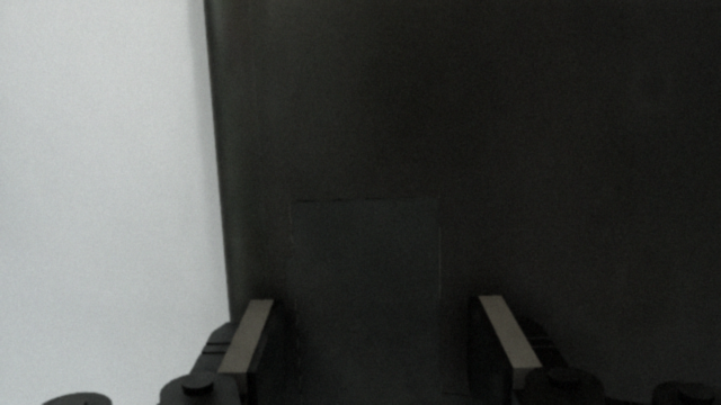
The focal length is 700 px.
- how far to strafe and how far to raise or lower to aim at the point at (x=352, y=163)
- 0.5 cm to the left and 4.0 cm up
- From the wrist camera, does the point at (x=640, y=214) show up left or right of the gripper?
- Right
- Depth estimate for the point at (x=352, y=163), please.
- About 14.8 cm
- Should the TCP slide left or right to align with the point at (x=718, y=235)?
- Right
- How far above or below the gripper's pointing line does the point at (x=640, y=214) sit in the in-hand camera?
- 2.9 cm up
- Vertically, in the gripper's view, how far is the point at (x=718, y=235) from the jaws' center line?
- 2.4 cm up
